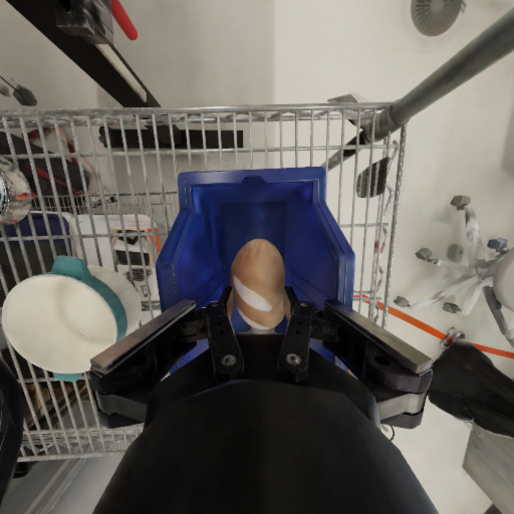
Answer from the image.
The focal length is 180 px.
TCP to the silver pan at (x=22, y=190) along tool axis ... 7.1 cm
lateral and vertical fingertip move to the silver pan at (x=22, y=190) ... Left: 29.2 cm and up: 10.8 cm
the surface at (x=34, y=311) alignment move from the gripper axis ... Left: 28.7 cm and down: 4.4 cm
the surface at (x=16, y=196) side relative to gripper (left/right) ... Left
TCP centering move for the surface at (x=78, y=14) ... Left: 21.5 cm and up: 31.3 cm
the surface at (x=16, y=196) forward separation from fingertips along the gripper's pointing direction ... 6.4 cm
